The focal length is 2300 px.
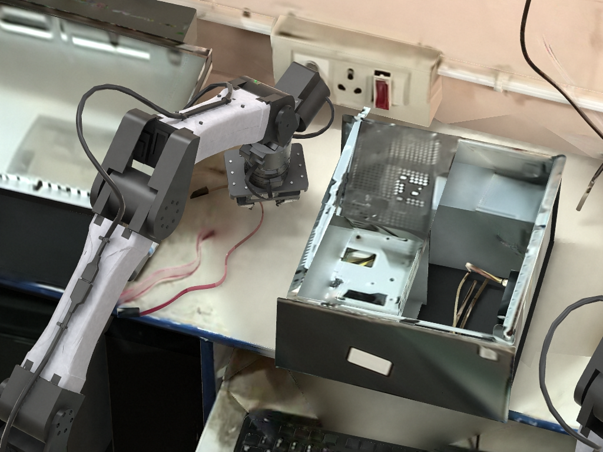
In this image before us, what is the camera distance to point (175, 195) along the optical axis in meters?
2.605

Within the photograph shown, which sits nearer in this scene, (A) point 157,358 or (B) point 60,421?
(B) point 60,421

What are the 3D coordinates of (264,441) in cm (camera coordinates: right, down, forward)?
(-4.7, 26.9, 285.7)

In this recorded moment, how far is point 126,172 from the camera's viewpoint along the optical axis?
261.7cm

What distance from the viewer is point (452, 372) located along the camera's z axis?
273.6 cm

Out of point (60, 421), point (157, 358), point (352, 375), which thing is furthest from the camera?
point (157, 358)

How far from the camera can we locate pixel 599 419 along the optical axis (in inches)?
91.32

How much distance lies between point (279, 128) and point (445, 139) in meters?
0.245

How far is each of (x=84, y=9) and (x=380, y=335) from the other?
26.08 inches

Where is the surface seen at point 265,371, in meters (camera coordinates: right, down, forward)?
(-0.047, 0.187, 2.964)

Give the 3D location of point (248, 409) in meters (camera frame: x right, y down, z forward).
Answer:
(-0.068, 0.234, 2.916)

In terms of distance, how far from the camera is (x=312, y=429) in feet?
9.432

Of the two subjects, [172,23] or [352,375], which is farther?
[172,23]

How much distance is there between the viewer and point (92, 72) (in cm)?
295.6

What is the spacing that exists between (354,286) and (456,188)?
219 mm

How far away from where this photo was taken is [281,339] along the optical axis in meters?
2.787

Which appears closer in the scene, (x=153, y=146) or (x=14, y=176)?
(x=153, y=146)

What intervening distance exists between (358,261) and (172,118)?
33.2 centimetres

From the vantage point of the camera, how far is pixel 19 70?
2958 millimetres

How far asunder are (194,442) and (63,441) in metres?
0.507

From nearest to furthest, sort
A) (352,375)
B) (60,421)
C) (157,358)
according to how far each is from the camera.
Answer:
1. (60,421)
2. (352,375)
3. (157,358)

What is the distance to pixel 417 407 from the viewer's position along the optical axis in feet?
9.591

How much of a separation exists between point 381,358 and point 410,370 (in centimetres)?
3.7
